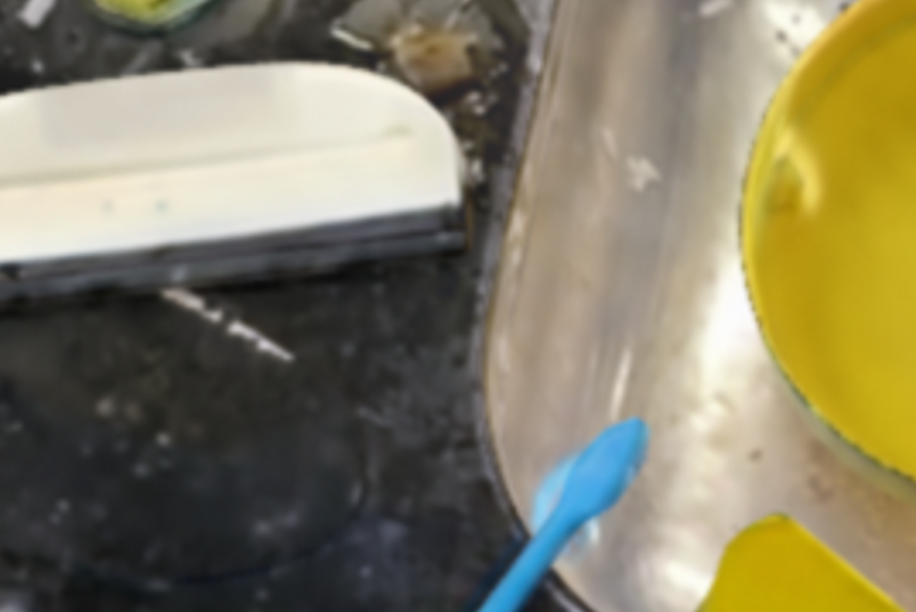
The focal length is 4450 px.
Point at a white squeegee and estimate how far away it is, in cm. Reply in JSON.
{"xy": [288, 179], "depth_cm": 105.8}
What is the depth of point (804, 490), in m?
1.210
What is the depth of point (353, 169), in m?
1.057
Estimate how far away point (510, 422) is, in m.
1.079
